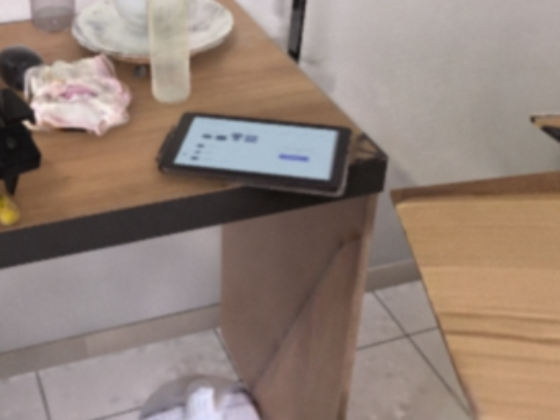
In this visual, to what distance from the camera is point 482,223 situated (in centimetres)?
52.7

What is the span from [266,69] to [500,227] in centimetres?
68.1

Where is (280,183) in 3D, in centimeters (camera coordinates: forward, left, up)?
(90.0, 0.0, 2.8)

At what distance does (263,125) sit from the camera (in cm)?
99.8

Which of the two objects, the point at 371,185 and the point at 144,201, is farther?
the point at 371,185

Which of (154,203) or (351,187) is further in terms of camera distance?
(351,187)

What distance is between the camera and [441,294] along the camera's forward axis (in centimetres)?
46.7

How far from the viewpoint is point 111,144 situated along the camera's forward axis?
0.970 m

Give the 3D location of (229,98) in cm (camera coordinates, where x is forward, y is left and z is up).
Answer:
(107.6, 6.6, 14.4)

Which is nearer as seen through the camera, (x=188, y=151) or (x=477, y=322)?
(x=477, y=322)

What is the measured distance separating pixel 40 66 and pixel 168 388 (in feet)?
2.597

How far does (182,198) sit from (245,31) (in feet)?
1.464

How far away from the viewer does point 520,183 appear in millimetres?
565

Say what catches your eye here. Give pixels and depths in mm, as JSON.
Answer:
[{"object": "white patterned cloth", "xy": [61, 95], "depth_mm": 1001}, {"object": "translucent bottle", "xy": [175, 77], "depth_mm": 1033}, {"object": "yellow screwdriver", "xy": [0, 201], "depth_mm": 823}, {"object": "tablet", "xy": [193, 152], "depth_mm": 941}]

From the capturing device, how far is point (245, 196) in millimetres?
925

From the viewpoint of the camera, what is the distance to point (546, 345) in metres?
0.430

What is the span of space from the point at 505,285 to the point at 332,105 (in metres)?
0.630

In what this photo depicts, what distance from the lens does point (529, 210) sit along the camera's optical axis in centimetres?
53.7
